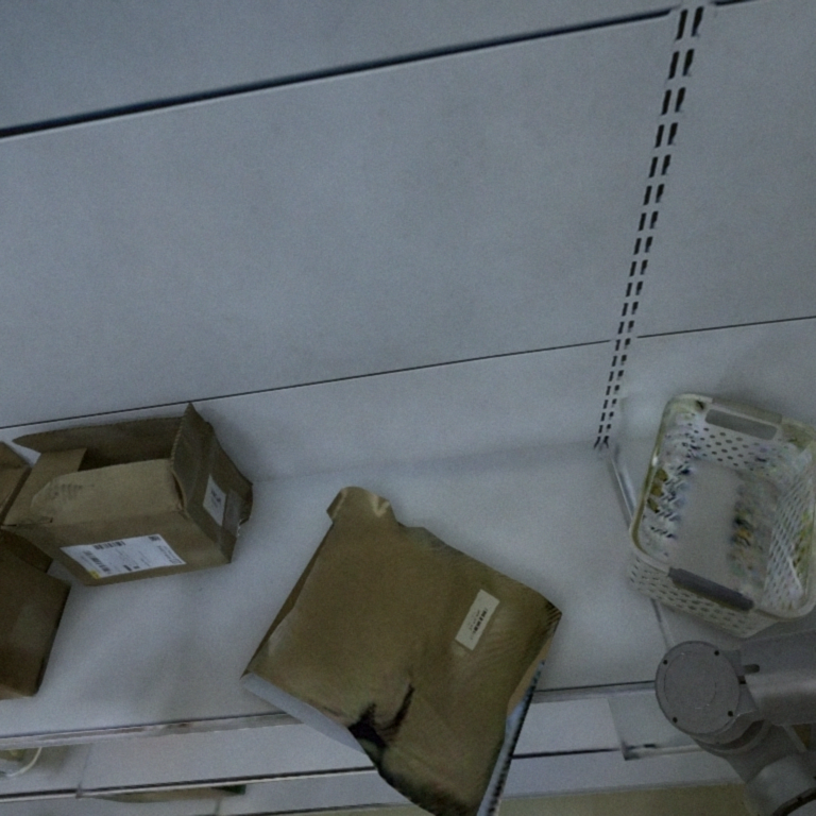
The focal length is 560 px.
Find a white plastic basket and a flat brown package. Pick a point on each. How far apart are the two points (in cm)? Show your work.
White plastic basket: at (695, 554), depth ≈ 62.3 cm
Flat brown package: at (397, 640), depth ≈ 58.4 cm
Difference in the image plane ≈ 33.9 cm
Depth difference = 62.3 - 58.4 = 3.9 cm
Straight-line distance = √(difference in the image plane² + depth difference²) = √(33.9² + 3.9²) = 34.1 cm
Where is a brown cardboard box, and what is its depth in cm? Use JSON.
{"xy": [137, 503], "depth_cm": 59.4}
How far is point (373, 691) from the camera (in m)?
0.557
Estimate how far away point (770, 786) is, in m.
0.342
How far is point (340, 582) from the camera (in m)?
0.637
